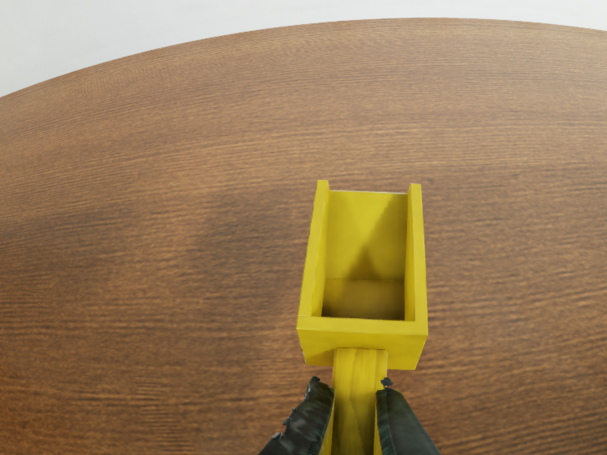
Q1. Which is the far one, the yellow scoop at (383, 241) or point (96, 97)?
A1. point (96, 97)

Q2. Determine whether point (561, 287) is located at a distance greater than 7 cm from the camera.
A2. yes

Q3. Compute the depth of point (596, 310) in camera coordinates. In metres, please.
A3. approx. 0.150 m

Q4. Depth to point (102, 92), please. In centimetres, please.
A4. approx. 27.8 cm

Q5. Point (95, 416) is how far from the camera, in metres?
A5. approx. 0.154 m

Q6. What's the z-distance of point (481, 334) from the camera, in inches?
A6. approx. 6.0 in

